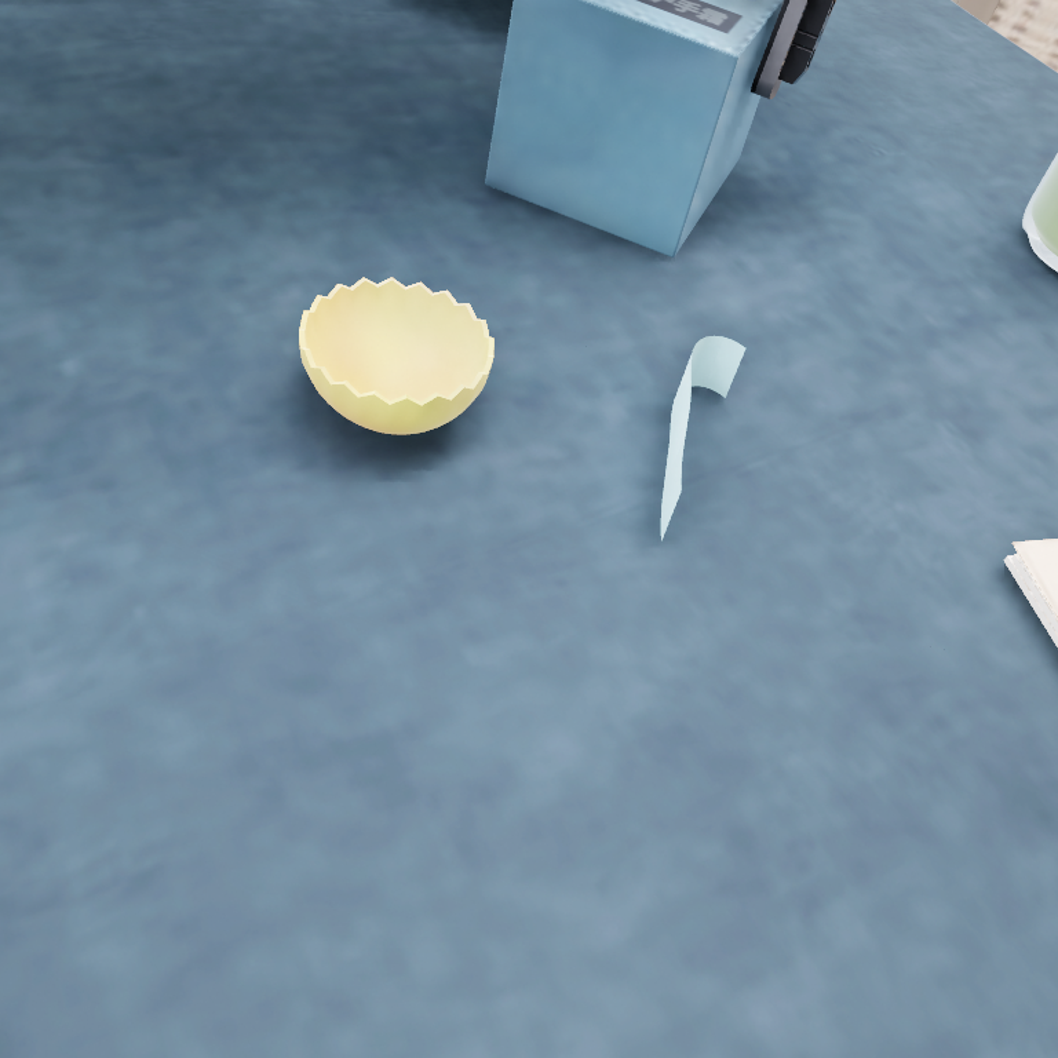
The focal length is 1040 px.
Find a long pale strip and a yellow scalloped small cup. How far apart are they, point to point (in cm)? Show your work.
Long pale strip: at (715, 375), depth ≈ 30.1 cm
Yellow scalloped small cup: at (393, 383), depth ≈ 27.5 cm
Difference in the image plane ≈ 8.9 cm
Depth difference = 30.1 - 27.5 = 2.6 cm
Total distance = sqrt(difference in the image plane^2 + depth difference^2) = sqrt(8.9^2 + 2.6^2) = 9.3 cm
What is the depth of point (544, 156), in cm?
33.9
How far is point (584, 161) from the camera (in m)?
0.336
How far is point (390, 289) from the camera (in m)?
0.270
